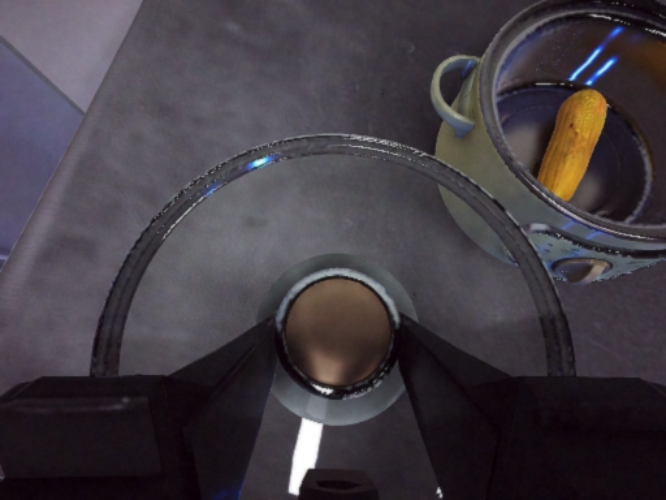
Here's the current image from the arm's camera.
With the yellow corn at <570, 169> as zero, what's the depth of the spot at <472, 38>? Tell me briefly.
14.6 cm.
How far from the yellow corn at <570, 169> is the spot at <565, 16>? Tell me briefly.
Roughly 13.9 cm in a straight line.
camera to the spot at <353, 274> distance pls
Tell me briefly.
12.1 cm, roughly.
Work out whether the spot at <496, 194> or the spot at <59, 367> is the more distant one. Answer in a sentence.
The more distant is the spot at <59, 367>.
